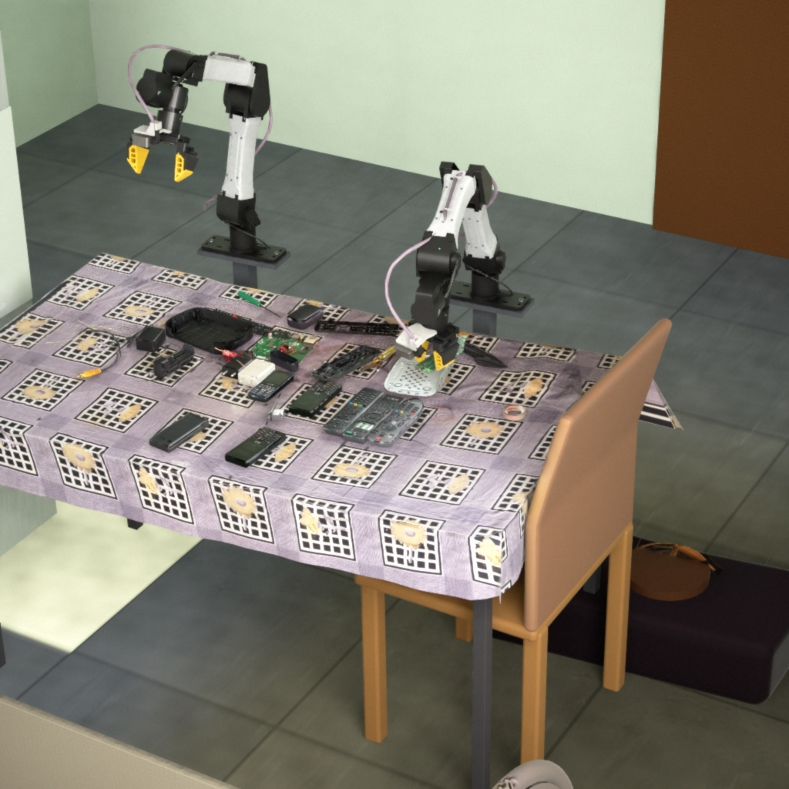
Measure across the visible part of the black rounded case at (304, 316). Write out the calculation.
Real size ≈ 8.5 cm
Edges: (289, 326), (320, 307)
Apparent size = √((320 - 289)² + (326 - 307)²) = 36 px
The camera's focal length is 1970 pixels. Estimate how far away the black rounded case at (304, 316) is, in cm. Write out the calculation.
Distance from the camera = focal length × real size / apparent size = 1970 × 8.5 / 36 = 465.1 cm
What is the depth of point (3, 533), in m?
4.872
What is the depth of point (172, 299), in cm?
451.2
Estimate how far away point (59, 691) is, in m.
4.427
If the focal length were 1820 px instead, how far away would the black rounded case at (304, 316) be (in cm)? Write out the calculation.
Distance from the camera = focal length × real size / apparent size = 1820 × 8.5 / 36 = 429.7 cm
